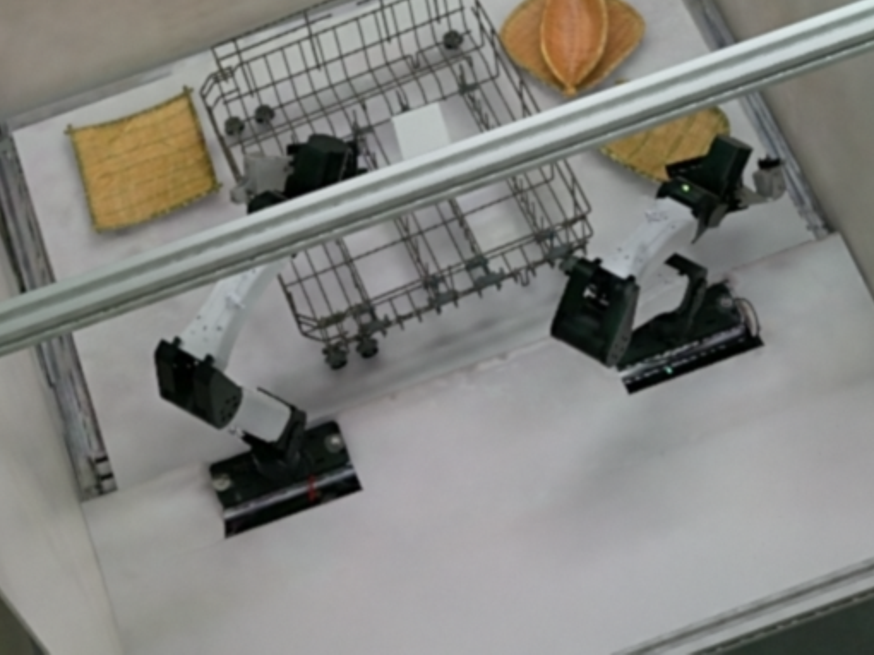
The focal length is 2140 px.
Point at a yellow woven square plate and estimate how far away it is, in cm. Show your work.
Location: (151, 167)
Edge pixels: (82, 179), (205, 141)
Apparent size = sqrt((205 - 82)^2 + (179 - 141)^2) = 129 px
Real size: about 20.7 cm
Distance = focal length * real size / apparent size = 2140 * 20.7 / 129 = 343.4 cm
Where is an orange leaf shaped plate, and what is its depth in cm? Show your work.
Location: (580, 0)
Edge pixels: (539, 23), (607, 23)
Apparent size = 607 - 539 = 68 px
Real size: about 11.0 cm
Distance = focal length * real size / apparent size = 2140 * 11.0 / 68 = 346.2 cm
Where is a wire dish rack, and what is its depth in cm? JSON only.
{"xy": [232, 129], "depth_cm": 343.5}
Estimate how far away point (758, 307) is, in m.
3.15
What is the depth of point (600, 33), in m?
3.42
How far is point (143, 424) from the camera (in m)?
3.20
